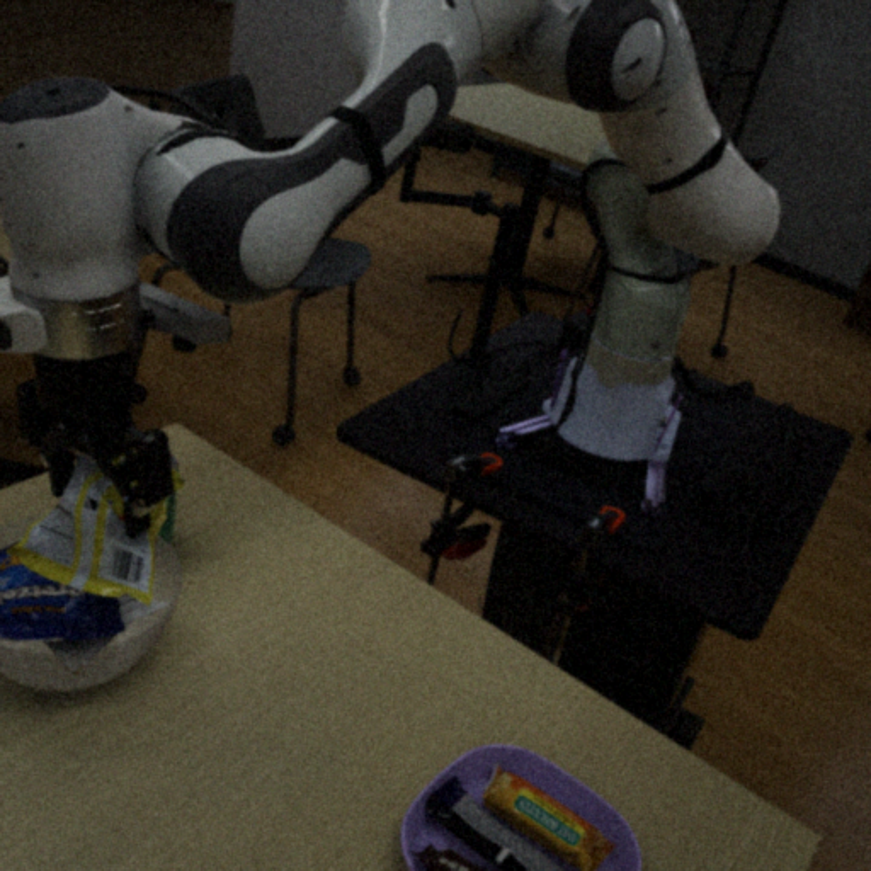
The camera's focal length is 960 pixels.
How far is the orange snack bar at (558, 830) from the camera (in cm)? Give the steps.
True size ≈ 11.7 cm
Endpoints: (487, 782), (603, 860)
Size in the image = √((603 − 487)² + (860 − 782)²) = 140 px
Distance = focal length × true size ÷ size in the image = 960 × 11.7 ÷ 140 = 80.2 cm
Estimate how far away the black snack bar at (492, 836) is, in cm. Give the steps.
True size ≈ 3.4 cm
Endpoints: (478, 854), (503, 825)
Size in the image = √((503 − 478)² + (854 − 825)²) = 38 px
Distance = focal length × true size ÷ size in the image = 960 × 3.4 ÷ 38 = 85.9 cm
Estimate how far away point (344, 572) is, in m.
1.093
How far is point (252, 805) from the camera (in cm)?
80.9
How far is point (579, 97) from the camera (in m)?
0.839
